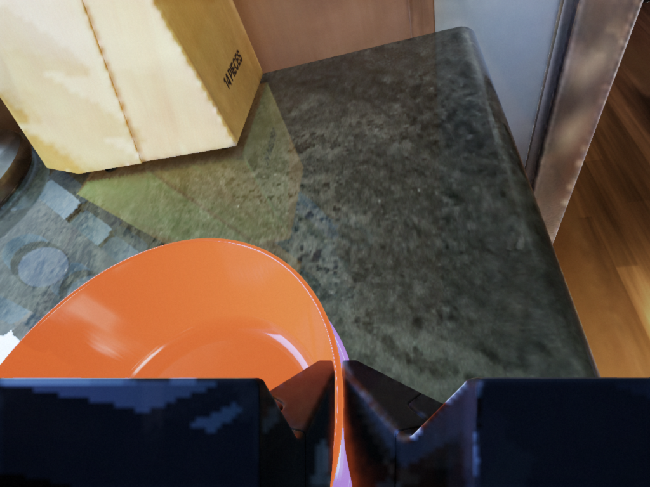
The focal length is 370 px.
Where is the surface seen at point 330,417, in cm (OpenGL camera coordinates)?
(0.1, -3.6, -7.7)

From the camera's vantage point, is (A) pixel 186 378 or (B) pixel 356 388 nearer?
(A) pixel 186 378

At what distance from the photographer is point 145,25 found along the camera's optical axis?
0.708 ft

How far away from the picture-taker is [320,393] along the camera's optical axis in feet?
0.218

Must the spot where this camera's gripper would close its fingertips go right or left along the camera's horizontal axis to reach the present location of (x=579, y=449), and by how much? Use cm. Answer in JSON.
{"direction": "right", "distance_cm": 1.7}

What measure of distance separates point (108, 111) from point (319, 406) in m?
0.287

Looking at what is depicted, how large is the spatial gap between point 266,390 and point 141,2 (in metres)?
0.248

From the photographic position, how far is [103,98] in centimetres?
25.9

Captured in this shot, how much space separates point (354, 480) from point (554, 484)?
0.055 m

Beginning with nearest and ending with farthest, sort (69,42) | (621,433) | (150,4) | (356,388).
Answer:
(621,433) → (356,388) → (150,4) → (69,42)

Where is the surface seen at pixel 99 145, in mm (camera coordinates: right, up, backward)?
(-181, 79, -296)

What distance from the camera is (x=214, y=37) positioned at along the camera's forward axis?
265 mm

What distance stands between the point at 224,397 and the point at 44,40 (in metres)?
0.294

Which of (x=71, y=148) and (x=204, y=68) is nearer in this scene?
(x=204, y=68)

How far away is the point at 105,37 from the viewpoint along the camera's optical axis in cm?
22.4

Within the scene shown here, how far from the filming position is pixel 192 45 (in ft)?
0.781

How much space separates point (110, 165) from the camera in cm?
31.4

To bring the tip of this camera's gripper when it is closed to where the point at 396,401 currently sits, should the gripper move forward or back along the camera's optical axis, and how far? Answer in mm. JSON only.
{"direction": "back", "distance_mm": 38}

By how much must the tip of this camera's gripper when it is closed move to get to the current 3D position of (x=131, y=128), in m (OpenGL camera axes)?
(-0.150, 0.125, -0.180)

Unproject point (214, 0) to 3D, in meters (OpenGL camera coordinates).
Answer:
(-0.081, 0.178, -0.269)

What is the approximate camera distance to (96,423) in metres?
0.029

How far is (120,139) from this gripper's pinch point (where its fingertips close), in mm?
276

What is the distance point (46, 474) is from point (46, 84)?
0.309m

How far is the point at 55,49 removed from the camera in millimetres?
232

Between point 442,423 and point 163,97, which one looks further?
point 163,97

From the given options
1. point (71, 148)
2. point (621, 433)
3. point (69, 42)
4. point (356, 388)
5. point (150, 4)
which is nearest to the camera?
point (621, 433)

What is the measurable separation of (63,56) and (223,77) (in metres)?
0.099
